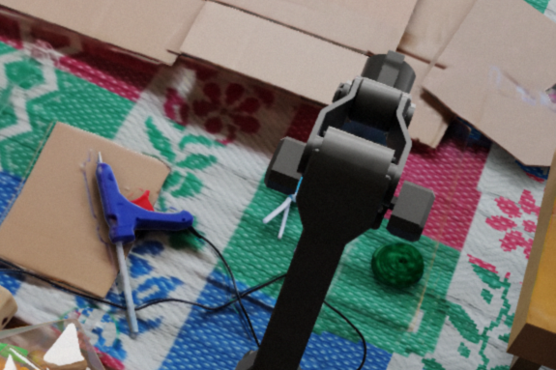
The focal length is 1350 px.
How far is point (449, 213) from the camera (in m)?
1.768
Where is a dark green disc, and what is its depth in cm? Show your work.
Location: (395, 266)
Opposite edges: (371, 265), (424, 265)
Span in the image = 424 − 371 = 53 px
Real span ≈ 6.7 cm
Distance = focal length × real span ÷ span in the image = 1350 × 6.7 ÷ 53 = 170.7 cm
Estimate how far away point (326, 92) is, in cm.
179.2
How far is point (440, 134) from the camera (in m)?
1.825
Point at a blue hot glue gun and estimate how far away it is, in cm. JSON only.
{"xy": [132, 212], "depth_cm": 168.2}
